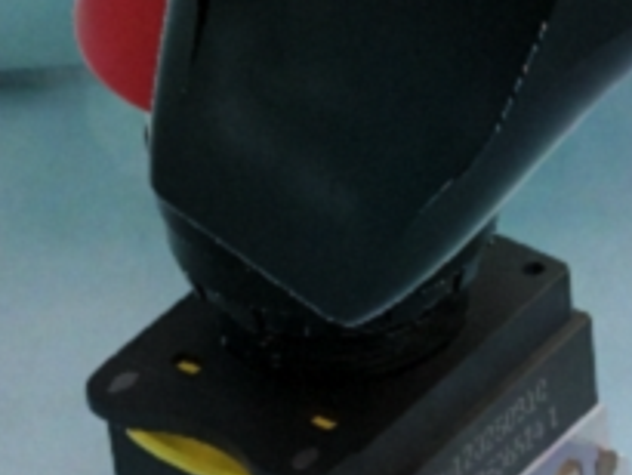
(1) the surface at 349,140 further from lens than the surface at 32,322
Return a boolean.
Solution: False
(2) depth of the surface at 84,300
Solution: The surface at 84,300 sits about 47.9 cm away.
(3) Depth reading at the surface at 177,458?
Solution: It's about 39.8 cm away.
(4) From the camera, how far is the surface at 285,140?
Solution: It's roughly 35.1 cm from the lens.
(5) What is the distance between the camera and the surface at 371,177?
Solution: About 34.9 cm.
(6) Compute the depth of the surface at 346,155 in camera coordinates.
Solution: Somewhere near 34.9 cm.
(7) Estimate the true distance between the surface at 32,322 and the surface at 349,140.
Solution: Straight line: 13.4 cm.
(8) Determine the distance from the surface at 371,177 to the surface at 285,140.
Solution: Approximately 0.7 cm.
